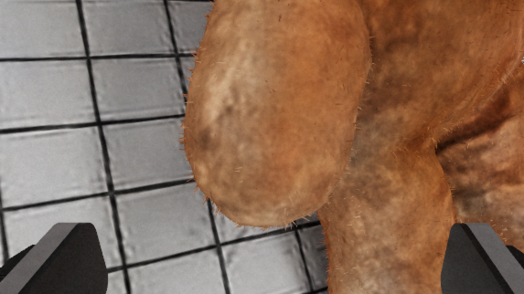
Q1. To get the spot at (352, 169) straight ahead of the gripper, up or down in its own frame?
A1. down

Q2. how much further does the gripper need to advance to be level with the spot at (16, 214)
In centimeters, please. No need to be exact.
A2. 7

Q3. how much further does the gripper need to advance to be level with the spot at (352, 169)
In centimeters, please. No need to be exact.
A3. 8

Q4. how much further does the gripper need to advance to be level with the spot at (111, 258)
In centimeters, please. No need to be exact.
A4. 7

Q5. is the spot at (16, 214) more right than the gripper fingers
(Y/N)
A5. N.

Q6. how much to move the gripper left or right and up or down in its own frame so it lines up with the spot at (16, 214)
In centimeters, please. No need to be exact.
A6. 12 left, 4 down

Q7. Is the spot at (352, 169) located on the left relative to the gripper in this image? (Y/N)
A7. N.

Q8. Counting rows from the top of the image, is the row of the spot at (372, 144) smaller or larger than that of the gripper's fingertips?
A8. Smaller.

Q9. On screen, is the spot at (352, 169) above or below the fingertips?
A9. Above.

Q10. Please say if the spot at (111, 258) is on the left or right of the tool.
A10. left

